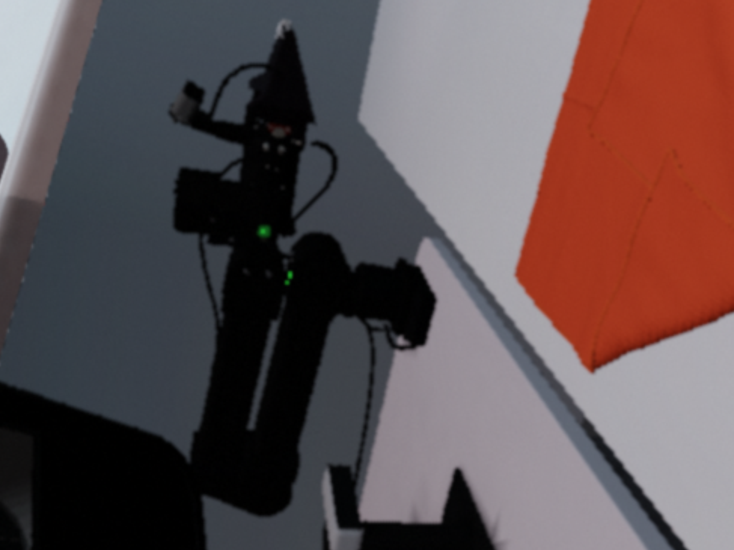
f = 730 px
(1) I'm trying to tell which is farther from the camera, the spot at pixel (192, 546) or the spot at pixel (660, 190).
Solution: The spot at pixel (660, 190).
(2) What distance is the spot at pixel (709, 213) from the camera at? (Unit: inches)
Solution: 2 inches from the camera.
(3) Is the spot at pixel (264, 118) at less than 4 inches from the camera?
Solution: Yep.
